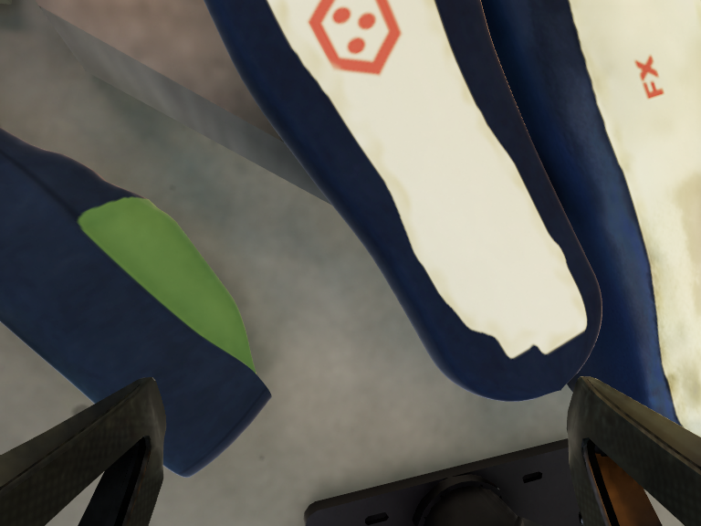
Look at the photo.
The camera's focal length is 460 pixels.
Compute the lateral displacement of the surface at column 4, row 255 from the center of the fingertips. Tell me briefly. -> My estimate is 13.8cm to the left.
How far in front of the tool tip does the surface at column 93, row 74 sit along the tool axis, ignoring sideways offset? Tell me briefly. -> 19.7cm from the fingertips.
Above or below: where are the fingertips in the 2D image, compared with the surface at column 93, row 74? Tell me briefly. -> The fingertips appear below the surface at column 93, row 74 in the 2D image.
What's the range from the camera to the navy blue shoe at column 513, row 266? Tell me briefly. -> Approximately 15.0cm.
